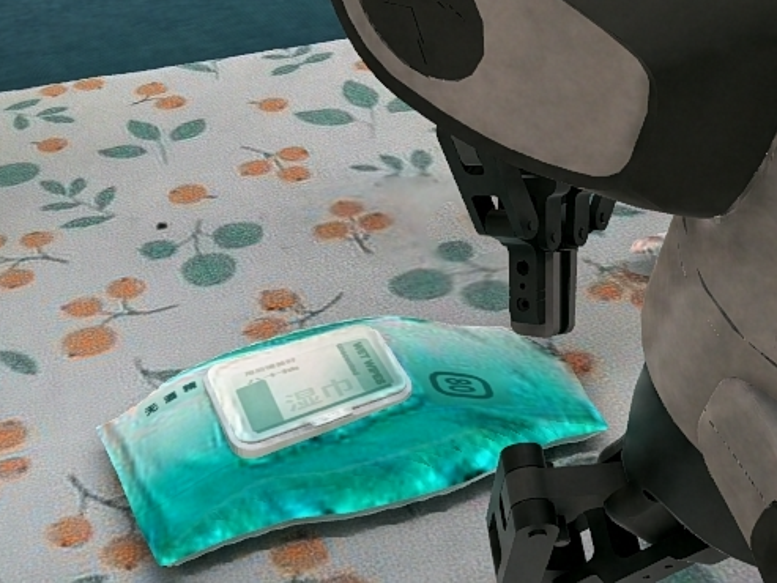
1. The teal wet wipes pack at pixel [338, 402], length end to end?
about 9 inches
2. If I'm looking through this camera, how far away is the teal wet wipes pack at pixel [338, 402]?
about 22 inches
